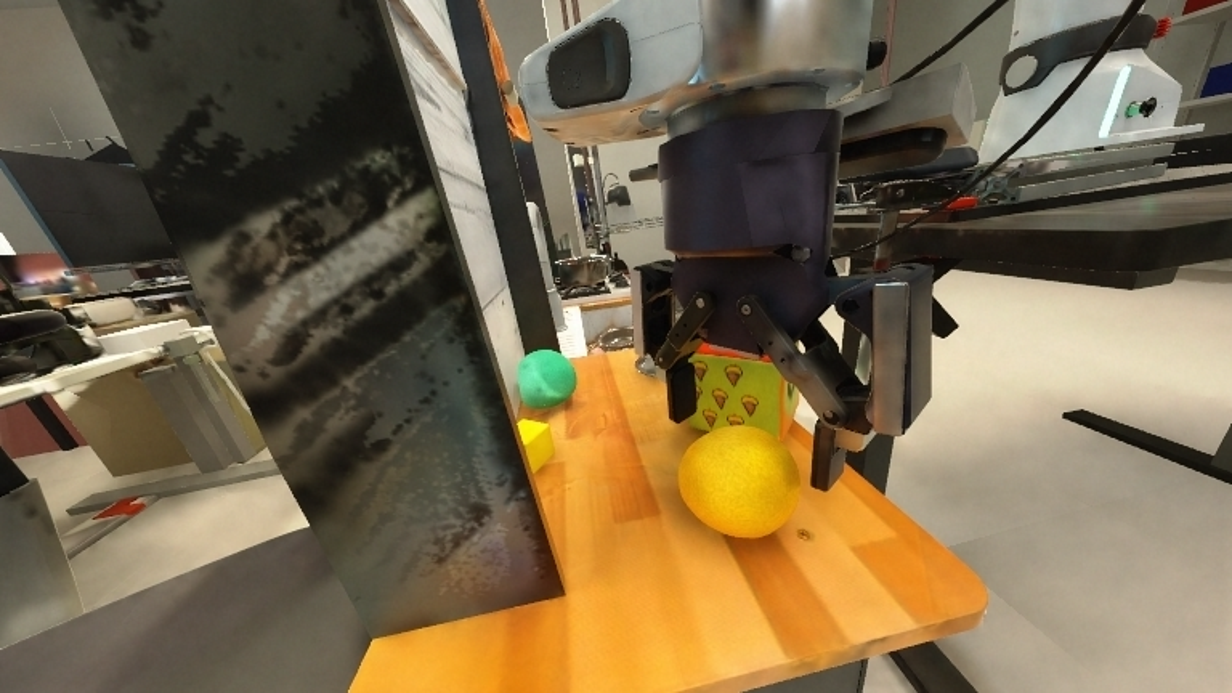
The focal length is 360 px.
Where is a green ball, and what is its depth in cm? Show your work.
Pixel: (539, 379)
Opposite edges: (518, 379), (577, 379)
Size in pixels = 577 - 518 = 59 px
Actual size: about 6.0 cm
Depth = focal length * actual size / size in pixels = 360 * 6.0 / 59 = 36.6 cm
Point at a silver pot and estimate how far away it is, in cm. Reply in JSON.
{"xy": [592, 275], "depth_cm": 86.1}
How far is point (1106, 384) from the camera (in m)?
1.246
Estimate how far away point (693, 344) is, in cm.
21.4
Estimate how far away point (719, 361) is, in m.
0.274
